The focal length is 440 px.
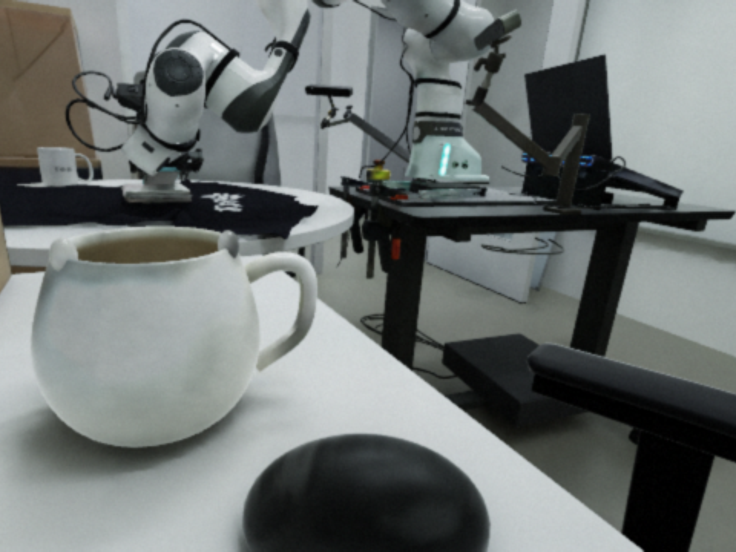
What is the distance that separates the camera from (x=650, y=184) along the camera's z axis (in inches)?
47.27

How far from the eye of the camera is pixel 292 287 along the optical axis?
0.475 metres

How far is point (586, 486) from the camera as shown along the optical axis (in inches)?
50.19

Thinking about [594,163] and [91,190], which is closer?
[91,190]

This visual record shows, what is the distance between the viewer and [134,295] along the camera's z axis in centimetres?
18.4

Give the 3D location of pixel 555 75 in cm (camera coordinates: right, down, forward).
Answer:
(51.7, -55.8, 126.7)

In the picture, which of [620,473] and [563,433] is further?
[563,433]

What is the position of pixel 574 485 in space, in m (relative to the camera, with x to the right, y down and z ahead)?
(0.571, 0.587, 1.275)

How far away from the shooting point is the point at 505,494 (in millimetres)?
216

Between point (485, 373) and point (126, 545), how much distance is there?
1424mm

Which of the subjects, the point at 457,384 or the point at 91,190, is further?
the point at 457,384

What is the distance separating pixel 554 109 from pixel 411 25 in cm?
54.4

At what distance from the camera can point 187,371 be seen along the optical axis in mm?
197

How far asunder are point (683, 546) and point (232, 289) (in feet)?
1.723

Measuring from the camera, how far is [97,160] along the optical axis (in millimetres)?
1789

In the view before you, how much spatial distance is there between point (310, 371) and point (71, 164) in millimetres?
1117

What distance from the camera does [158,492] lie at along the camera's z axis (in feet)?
0.634
